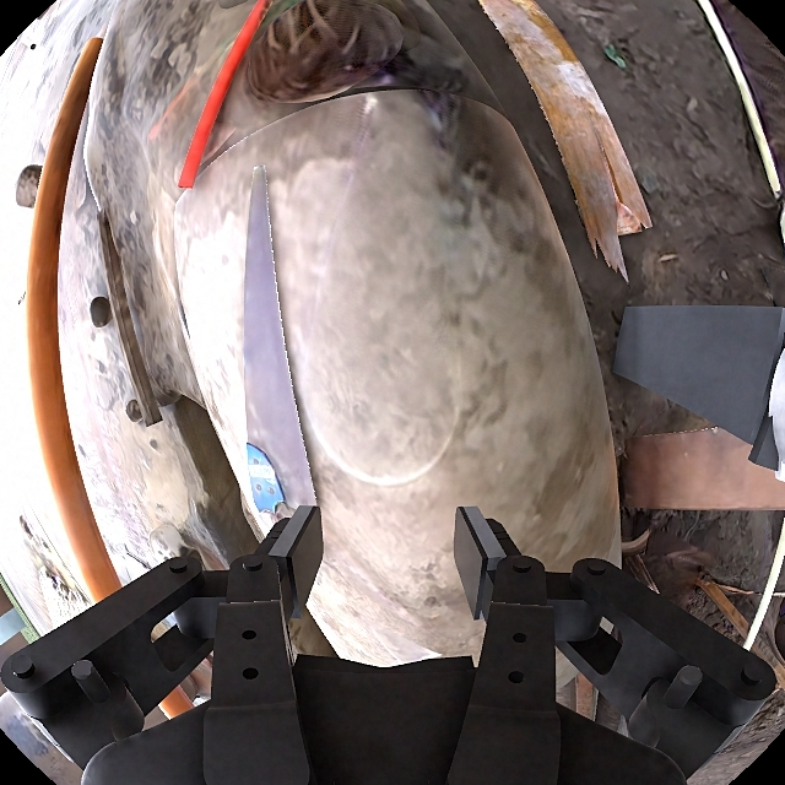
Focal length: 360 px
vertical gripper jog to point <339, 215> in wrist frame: 20.6 cm up
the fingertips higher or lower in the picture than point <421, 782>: Higher
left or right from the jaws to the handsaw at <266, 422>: Left
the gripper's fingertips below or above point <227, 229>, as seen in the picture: Below
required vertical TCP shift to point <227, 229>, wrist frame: 21.1 cm up
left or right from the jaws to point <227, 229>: Left
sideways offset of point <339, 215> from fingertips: 5.3 cm left
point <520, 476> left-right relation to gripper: Right
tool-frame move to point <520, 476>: 14.7 cm right / 7.3 cm down / 25.6 cm forward
